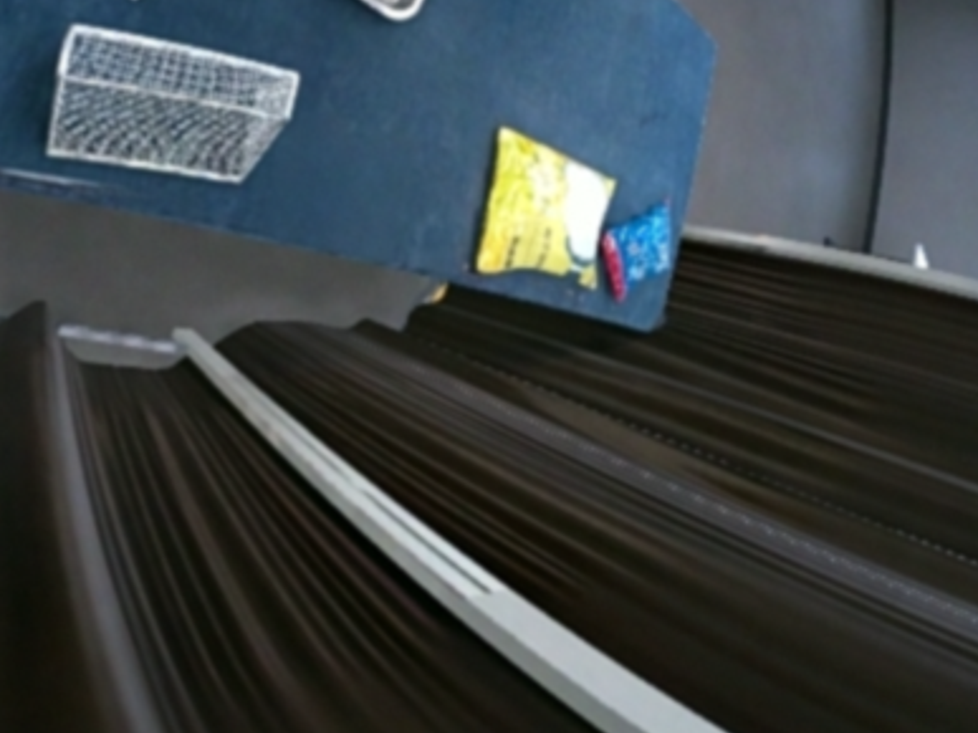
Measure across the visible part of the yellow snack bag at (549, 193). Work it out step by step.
Real size ≈ 15.9 cm
Endpoints: (537, 267), (557, 151)
Size in pixels = sqrt((557 - 537)^2 + (267 - 151)^2) = 118 px
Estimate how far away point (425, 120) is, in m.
0.67
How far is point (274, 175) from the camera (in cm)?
57.4
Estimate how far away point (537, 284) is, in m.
0.85
